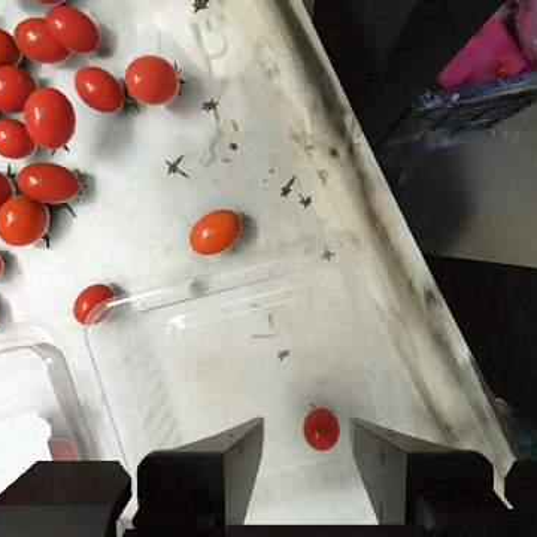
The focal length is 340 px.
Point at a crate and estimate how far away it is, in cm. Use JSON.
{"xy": [448, 111], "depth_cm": 76.9}
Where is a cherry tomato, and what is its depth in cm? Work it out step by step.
Pixel: (212, 240)
Endpoints: (195, 251), (235, 212)
Size in the image = √((235 - 195)² + (251 - 212)²) = 56 px
Actual size ≈ 3.5 cm
Depth = focal length × actual size / size in the image = 340 × 3.5 / 56 = 21.2 cm
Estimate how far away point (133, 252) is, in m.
0.236
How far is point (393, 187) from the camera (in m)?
1.028
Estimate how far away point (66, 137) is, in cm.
19.6
